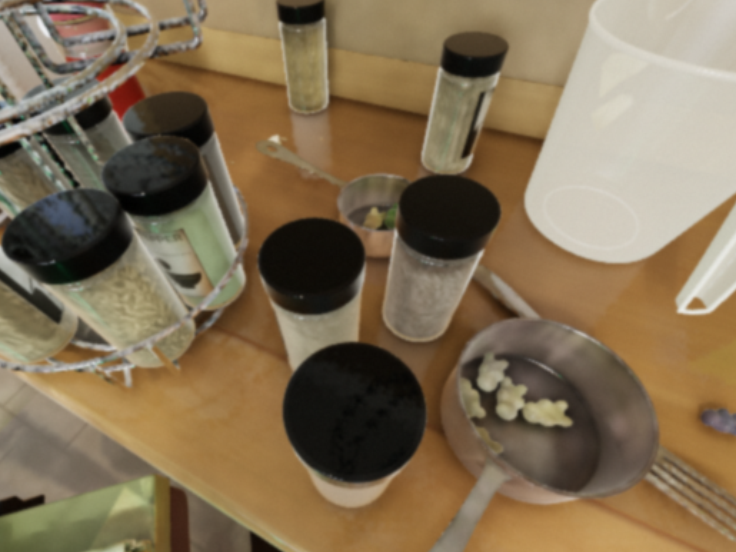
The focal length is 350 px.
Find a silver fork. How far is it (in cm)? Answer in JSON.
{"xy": [663, 488], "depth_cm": 16.2}
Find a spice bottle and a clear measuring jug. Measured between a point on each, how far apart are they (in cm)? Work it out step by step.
Spice bottle: pixel (465, 95), depth ≈ 25.3 cm
Clear measuring jug: pixel (640, 75), depth ≈ 16.1 cm
Offset in the image plane ≈ 6.7 cm
Depth offset = 25.3 − 16.1 = 9.2 cm
Distance = √(offset in the image plane² + depth offset²) = √(6.7² + 9.2²) = 11.4 cm
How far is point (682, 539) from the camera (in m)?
0.16
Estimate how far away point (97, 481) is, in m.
1.02
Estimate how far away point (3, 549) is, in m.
0.26
